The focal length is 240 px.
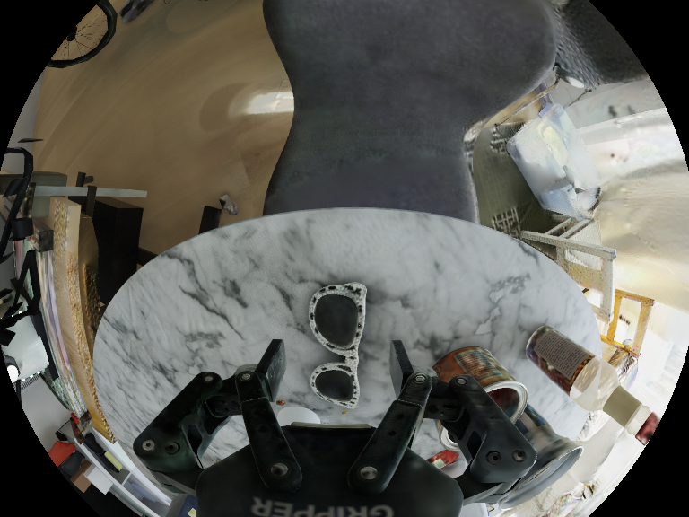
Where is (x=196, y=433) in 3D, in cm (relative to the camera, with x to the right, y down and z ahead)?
(-6.4, 7.6, 7.3)

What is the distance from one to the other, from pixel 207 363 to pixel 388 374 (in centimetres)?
17.9

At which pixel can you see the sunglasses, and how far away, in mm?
(328,313), 182 mm

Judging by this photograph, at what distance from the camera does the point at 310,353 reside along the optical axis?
202mm

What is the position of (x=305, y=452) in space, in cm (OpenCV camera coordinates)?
(-1.3, 6.4, 6.2)

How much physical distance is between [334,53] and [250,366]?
1.393 feet

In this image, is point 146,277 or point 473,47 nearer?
point 146,277

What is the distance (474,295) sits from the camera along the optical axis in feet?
0.633

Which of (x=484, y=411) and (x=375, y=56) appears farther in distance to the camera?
(x=375, y=56)

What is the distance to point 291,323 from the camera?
196 mm

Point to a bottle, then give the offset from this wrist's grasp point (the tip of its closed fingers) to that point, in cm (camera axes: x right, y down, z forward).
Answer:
(564, 354), offset (20.7, 3.0, -0.4)

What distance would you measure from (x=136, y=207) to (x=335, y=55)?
96.4 centimetres

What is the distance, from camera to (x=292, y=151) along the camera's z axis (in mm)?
448

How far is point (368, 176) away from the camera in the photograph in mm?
465

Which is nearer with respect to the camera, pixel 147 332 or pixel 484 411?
pixel 484 411

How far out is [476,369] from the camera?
6.53 inches

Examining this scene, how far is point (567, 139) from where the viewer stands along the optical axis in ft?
2.205

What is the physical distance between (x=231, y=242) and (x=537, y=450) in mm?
312

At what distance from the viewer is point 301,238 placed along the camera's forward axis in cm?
18.4
